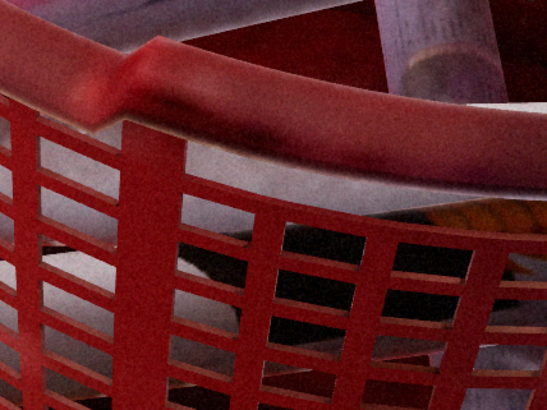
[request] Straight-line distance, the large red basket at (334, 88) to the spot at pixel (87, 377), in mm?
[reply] around 157 millimetres
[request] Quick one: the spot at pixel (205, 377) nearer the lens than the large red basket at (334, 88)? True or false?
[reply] false
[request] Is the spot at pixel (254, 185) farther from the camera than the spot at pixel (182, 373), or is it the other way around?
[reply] the spot at pixel (254, 185)
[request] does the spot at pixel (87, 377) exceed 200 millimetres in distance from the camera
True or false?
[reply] true
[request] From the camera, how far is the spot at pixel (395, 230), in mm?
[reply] around 520 millimetres
